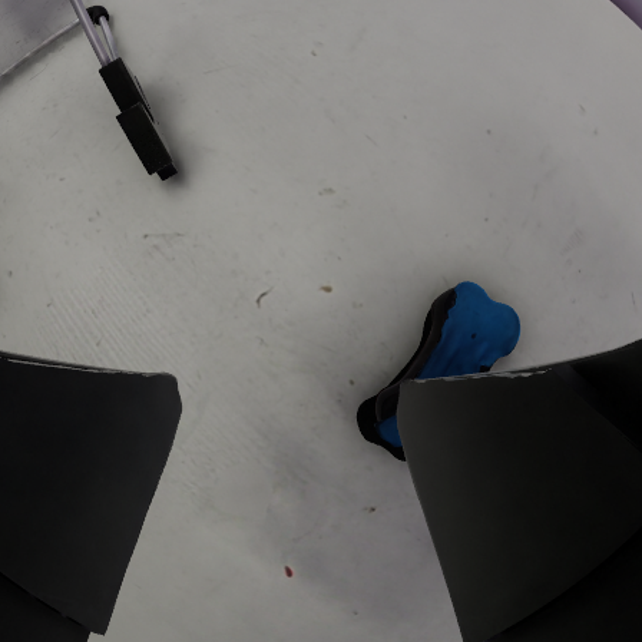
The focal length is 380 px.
| pixel x=403, y=533 or pixel x=128, y=116 farther away | Pixel x=403, y=533. |
| pixel x=128, y=116 → pixel x=406, y=330 length | 156 mm. |
| pixel x=503, y=581 distance from viewpoint | 40 mm. |
